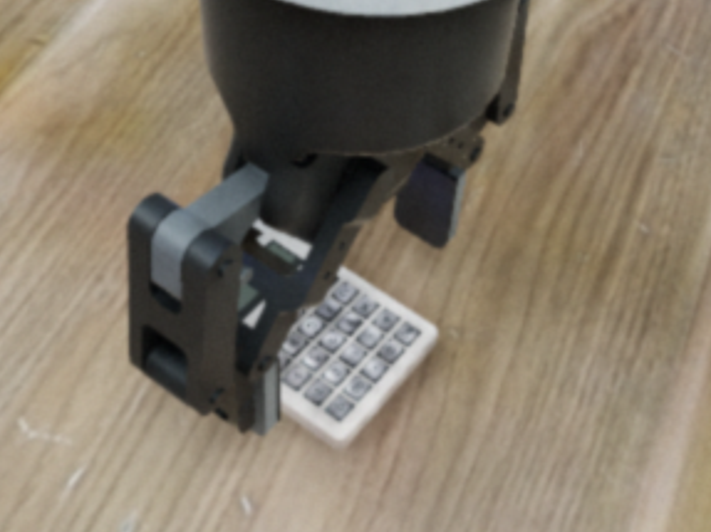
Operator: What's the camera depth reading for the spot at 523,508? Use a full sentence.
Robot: The spot at 523,508 is at a depth of 36.1 centimeters.
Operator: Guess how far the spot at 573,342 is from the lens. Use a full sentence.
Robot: Relative to the camera, the spot at 573,342 sits at a depth of 40.0 centimeters.
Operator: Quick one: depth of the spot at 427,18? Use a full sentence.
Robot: In camera coordinates, the spot at 427,18 has a depth of 22.7 centimeters.
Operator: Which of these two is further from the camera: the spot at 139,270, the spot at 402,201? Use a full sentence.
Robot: Measured from the camera, the farther of the spot at 139,270 and the spot at 402,201 is the spot at 402,201.
